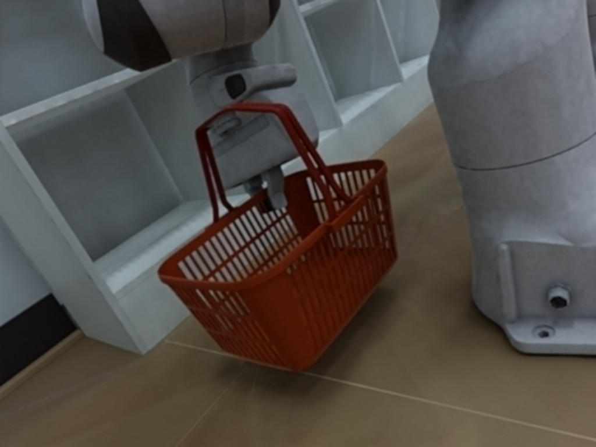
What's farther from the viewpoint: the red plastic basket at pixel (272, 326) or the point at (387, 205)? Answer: The point at (387, 205)
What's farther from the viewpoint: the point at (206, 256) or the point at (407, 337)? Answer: The point at (206, 256)
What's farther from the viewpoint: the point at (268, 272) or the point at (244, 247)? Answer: The point at (244, 247)
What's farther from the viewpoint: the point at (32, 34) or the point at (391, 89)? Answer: The point at (391, 89)
